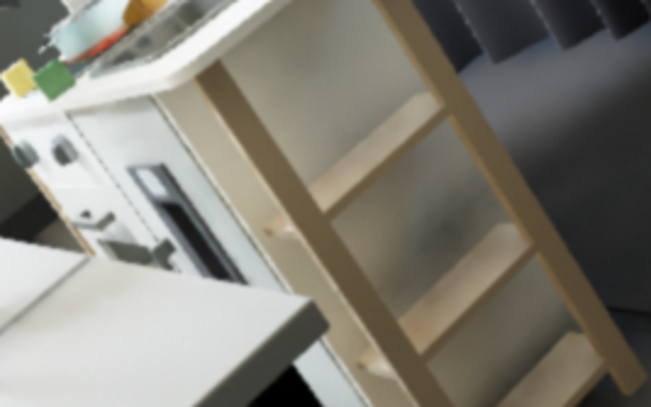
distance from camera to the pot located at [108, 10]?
Approximately 141.1 centimetres.
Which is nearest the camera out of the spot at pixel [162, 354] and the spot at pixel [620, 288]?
That's the spot at pixel [162, 354].
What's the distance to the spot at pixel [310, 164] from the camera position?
112.5 centimetres from the camera.
